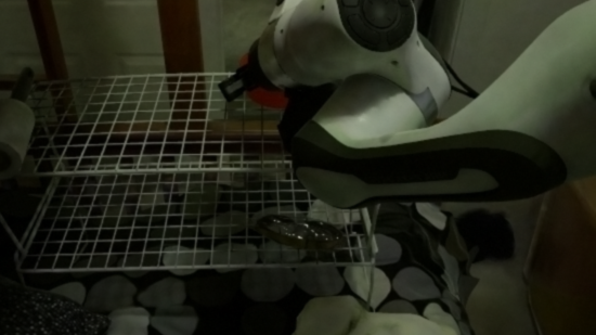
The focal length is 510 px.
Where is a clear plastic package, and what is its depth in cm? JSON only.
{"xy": [307, 234], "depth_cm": 78.3}
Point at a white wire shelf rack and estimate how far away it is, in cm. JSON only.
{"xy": [366, 230], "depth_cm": 80.5}
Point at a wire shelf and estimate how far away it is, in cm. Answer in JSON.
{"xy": [163, 76], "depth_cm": 85.2}
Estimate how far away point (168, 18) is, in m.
1.013
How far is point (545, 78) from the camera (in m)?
0.304
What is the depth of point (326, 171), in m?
0.458
